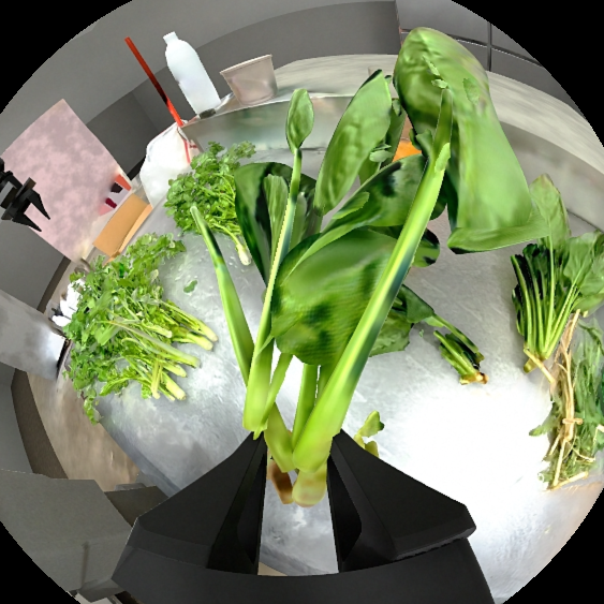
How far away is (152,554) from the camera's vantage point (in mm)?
21

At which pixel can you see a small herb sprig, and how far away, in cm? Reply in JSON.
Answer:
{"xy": [109, 332], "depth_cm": 23.2}

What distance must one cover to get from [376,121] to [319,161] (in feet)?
1.179

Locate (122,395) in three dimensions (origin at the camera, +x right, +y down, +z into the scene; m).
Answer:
(-0.253, 0.128, 0.262)

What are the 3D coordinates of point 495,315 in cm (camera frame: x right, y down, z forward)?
(20.7, 1.1, 20.5)

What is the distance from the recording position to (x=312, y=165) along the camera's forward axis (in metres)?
0.388

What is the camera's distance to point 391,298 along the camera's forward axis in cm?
7.1

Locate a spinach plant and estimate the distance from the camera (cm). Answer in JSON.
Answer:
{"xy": [411, 308], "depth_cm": 18.6}

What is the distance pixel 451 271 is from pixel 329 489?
0.251 meters

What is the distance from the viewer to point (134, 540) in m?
0.022

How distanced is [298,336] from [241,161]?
0.512m

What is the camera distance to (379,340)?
0.216m

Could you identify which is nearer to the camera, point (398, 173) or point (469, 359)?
point (398, 173)

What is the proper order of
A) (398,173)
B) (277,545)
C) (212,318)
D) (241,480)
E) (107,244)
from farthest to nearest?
(107,244) → (212,318) → (277,545) → (398,173) → (241,480)

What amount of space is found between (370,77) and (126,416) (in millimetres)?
415

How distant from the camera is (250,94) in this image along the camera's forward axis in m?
0.355

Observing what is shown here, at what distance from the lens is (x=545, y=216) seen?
6.27 inches

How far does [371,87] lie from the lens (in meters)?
0.083

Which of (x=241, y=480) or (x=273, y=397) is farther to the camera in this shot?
(x=273, y=397)
